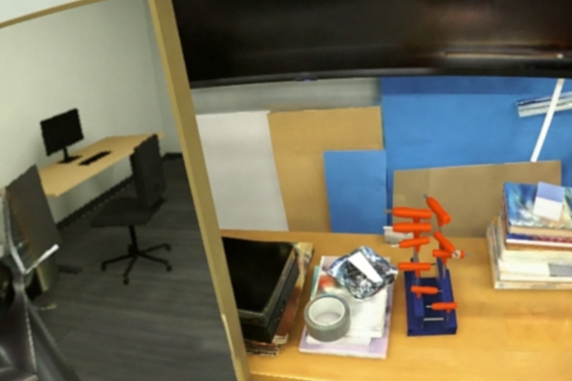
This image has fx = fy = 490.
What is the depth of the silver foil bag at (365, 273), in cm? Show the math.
Real size ≈ 12.4 cm
Endpoints: (345, 255), (382, 289)
Size in the image = √((382 − 345)² + (289 − 255)²) = 50 px
Depth = focal length × real size ÷ size in the image = 490 × 12.4 ÷ 50 = 121.5 cm
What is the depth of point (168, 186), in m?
0.84
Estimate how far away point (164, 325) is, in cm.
105.9
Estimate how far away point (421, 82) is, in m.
1.36
